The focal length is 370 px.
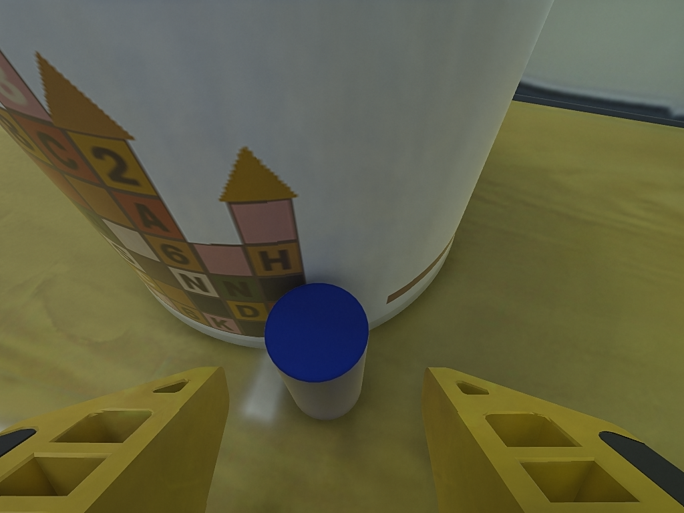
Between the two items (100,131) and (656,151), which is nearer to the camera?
(100,131)

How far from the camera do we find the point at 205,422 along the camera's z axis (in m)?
0.078

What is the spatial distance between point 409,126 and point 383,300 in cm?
8.0

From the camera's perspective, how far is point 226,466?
0.436 feet

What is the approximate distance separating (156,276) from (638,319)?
0.196 metres

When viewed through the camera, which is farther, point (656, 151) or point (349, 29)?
point (656, 151)

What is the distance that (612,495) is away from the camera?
49mm

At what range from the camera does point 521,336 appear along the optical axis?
0.519ft

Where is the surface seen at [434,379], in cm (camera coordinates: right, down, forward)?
(2.0, 2.6, 7.9)

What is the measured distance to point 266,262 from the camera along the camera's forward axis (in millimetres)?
100

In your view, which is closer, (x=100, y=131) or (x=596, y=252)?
(x=100, y=131)

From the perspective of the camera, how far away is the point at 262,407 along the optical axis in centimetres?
14.4

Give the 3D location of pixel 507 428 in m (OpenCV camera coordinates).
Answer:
(0.030, 0.031, 0.067)

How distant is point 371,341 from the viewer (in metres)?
0.158

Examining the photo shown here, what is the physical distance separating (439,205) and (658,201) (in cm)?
16.7

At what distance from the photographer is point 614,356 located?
15.3 centimetres

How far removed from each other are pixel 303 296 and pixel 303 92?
58 millimetres

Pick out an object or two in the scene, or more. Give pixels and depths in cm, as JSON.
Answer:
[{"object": "blue cylinder block", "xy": [296, 343], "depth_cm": 9.7}]
